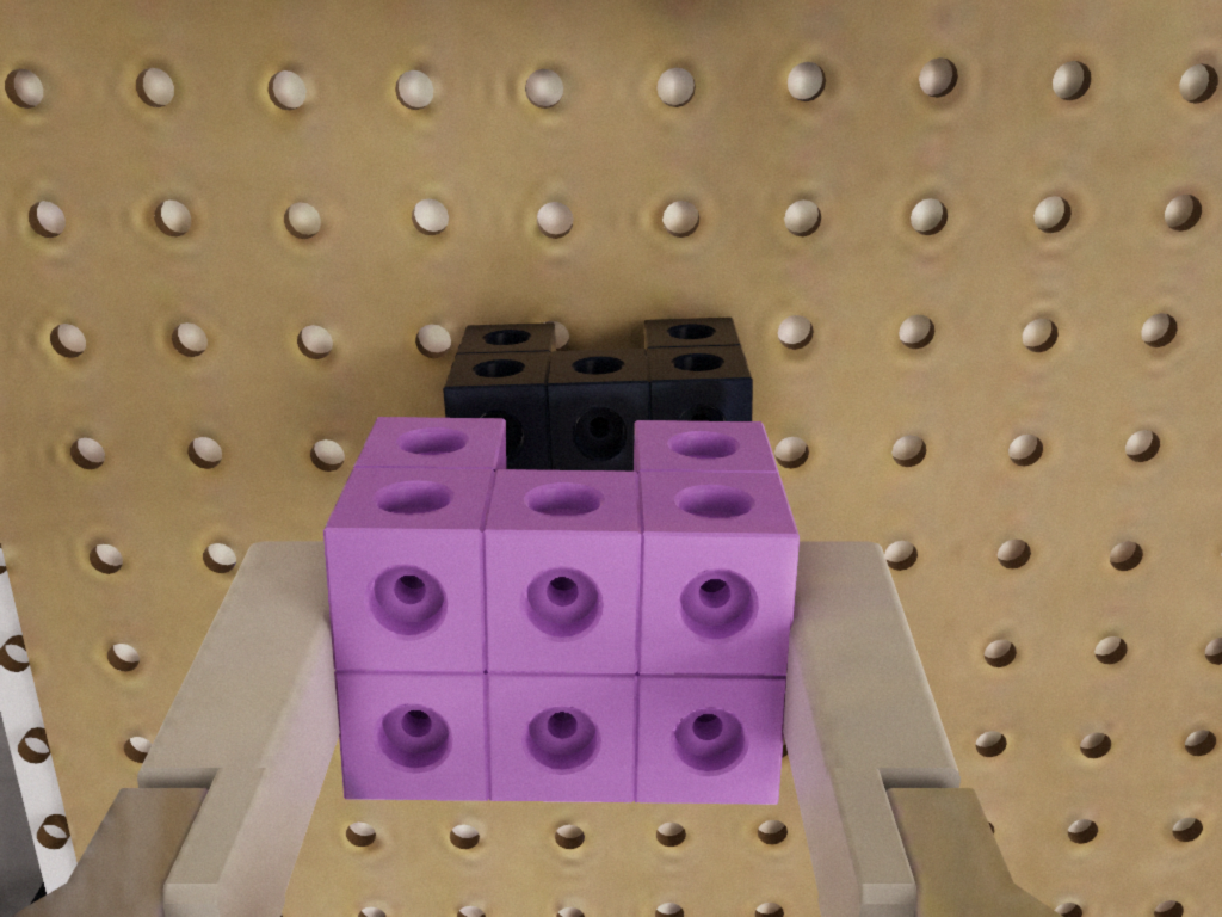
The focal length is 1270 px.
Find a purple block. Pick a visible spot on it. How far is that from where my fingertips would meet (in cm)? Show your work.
Where the fingertips would meet: at (566, 598), depth ≈ 18.7 cm
Purple block: at (495, 688), depth ≈ 16.6 cm
Forward = object depth - fingertip depth = 16.6 - 18.7 = -2.1 cm
Right of the fingertips ≈ -0.9 cm
Down from the fingertips ≈ 0.9 cm
Total distance = √(forward² + right² + down²) = √((-2.1)² + (-0.9)² + 0.9²) = 2.5 cm
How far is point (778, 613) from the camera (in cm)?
16.2
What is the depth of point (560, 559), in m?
0.159
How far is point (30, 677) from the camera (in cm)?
30.1
